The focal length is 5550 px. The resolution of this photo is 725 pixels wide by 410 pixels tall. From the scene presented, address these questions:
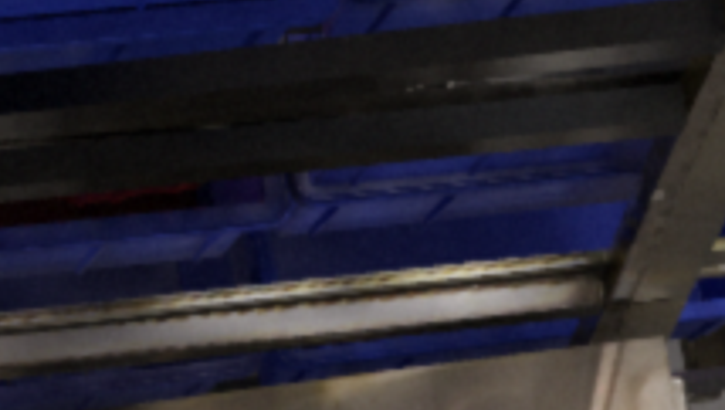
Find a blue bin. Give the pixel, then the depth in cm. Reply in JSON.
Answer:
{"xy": [506, 191], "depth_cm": 462.9}

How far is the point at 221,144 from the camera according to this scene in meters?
4.105

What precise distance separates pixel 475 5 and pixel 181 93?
27.1cm

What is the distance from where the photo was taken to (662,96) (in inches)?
164.93

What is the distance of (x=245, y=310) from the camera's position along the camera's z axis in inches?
183.57

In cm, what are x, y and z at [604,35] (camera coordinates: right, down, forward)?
(17.3, -12.1, 396.3)

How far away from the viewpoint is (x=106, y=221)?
445.2cm

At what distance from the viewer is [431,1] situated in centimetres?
405.5

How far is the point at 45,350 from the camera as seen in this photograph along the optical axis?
4617 mm

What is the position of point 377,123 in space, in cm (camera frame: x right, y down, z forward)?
(1.1, -6.1, 413.5)

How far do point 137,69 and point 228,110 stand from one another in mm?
192

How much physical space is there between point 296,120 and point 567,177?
17.38 inches

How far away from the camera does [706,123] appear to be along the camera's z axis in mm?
4209

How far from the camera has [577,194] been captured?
4.683 metres
